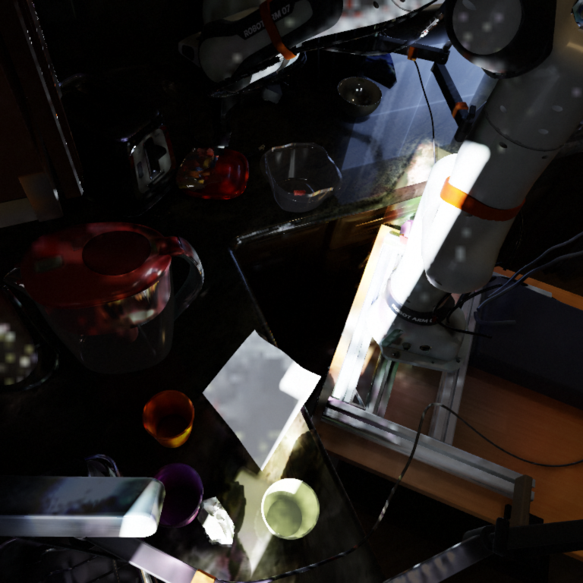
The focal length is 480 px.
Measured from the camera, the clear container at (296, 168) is 1.140 meters away.
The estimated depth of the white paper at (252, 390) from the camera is 0.857 meters.
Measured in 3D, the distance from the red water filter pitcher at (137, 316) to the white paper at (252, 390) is 0.263 meters.
